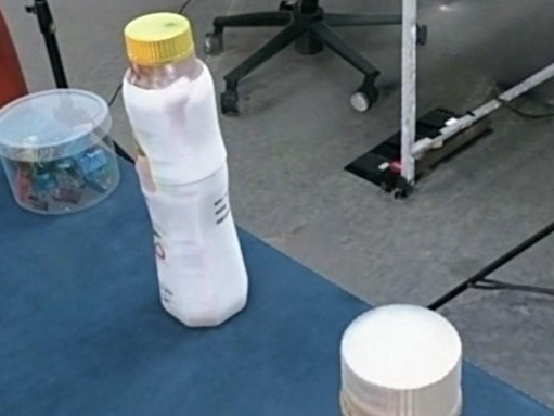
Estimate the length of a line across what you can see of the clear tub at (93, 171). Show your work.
Actual size ≈ 9.2 cm
Edges: (11, 189), (118, 164)
Apparent size = √((118 − 11)² + (189 − 164)²) = 110 px
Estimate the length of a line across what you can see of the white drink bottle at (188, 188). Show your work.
Actual size ≈ 5.5 cm
Edges: (145, 196), (227, 182)
Apparent size = √((227 − 145)² + (196 − 182)²) = 83 px
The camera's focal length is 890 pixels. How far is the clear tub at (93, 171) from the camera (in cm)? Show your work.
Depth = focal length × actual size ÷ apparent size = 890 × 9.2 ÷ 110 = 74.4 cm
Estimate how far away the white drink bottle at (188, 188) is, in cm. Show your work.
Depth = focal length × actual size ÷ apparent size = 890 × 5.5 ÷ 83 = 59.0 cm
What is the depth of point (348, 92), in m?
2.404
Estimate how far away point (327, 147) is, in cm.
219.6
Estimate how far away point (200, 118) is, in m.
0.549
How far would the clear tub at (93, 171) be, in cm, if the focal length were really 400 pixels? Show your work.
Depth = focal length × actual size ÷ apparent size = 400 × 9.2 ÷ 110 = 33.5 cm
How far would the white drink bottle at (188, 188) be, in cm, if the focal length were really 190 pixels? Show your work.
Depth = focal length × actual size ÷ apparent size = 190 × 5.5 ÷ 83 = 12.6 cm
